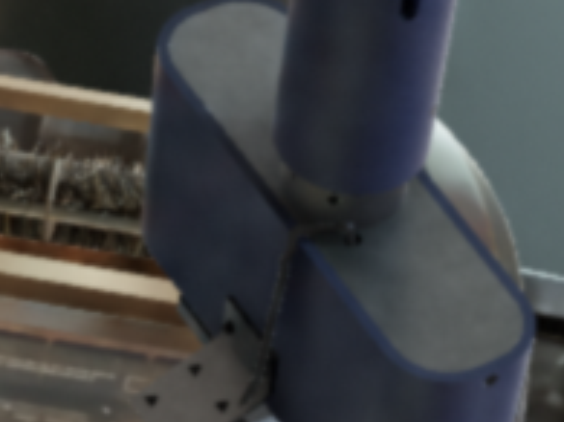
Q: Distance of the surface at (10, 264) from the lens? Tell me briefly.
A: Looking through the camera, the surface at (10, 264) is about 2.21 meters away.
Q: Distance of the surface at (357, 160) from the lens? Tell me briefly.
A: Looking through the camera, the surface at (357, 160) is about 1.81 meters away.
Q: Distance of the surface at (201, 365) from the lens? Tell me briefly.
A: Looking through the camera, the surface at (201, 365) is about 1.89 meters away.
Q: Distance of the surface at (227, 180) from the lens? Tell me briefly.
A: Looking through the camera, the surface at (227, 180) is about 1.86 meters away.
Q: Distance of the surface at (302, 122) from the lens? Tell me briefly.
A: Looking through the camera, the surface at (302, 122) is about 1.80 meters away.
